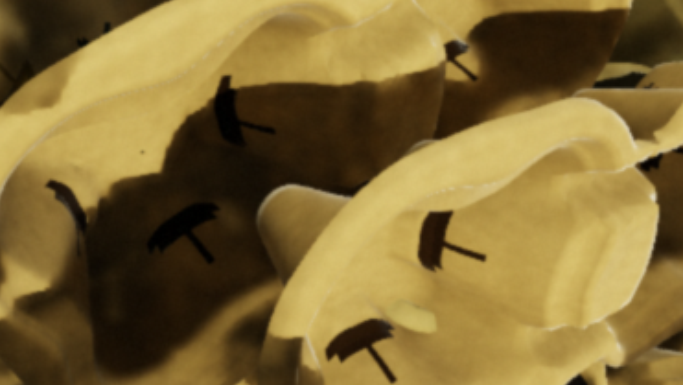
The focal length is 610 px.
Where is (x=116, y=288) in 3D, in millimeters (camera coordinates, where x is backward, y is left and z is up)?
(-170, 65, -28)

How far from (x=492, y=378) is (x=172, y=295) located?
3.78 inches

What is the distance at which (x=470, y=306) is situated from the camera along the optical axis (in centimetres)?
18.9

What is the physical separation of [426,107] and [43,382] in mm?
113

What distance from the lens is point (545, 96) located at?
0.227 m

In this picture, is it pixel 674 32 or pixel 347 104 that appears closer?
pixel 347 104

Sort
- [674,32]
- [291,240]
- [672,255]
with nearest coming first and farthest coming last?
[291,240] → [672,255] → [674,32]

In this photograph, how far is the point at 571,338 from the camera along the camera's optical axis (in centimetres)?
19.2

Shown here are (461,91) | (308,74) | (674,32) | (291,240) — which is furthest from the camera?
(674,32)

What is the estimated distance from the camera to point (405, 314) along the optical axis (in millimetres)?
192

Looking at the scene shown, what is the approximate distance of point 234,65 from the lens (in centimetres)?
15.9

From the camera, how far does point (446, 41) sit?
22.4 centimetres

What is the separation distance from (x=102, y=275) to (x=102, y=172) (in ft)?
0.109

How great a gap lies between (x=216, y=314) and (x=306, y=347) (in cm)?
6.0

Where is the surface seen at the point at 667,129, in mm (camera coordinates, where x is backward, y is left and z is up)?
(-159, -78, 15)

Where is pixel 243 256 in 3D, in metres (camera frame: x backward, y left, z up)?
(-0.175, 0.029, -0.019)

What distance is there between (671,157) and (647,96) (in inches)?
2.70

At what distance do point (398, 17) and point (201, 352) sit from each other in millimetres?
102

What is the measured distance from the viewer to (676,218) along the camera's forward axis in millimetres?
252

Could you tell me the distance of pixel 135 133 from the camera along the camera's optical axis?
0.158 metres

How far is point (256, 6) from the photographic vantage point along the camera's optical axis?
0.365ft

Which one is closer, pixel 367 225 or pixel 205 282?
pixel 367 225
